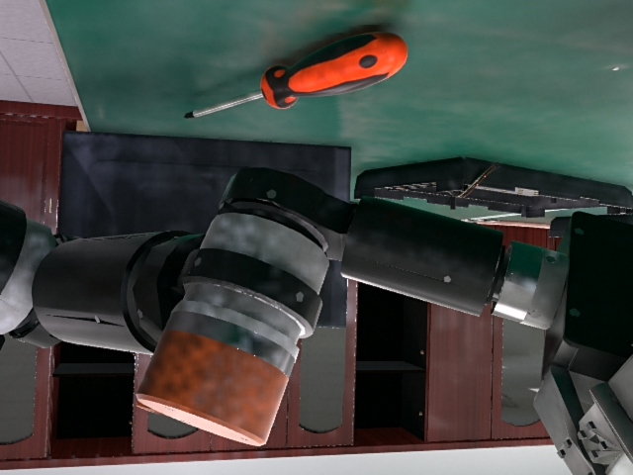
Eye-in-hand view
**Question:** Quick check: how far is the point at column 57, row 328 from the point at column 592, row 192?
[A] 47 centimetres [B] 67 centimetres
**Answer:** B

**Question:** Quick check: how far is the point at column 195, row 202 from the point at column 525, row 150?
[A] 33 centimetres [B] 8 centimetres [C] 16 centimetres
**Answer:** A

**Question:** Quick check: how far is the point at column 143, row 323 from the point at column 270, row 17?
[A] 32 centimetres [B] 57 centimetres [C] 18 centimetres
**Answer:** C

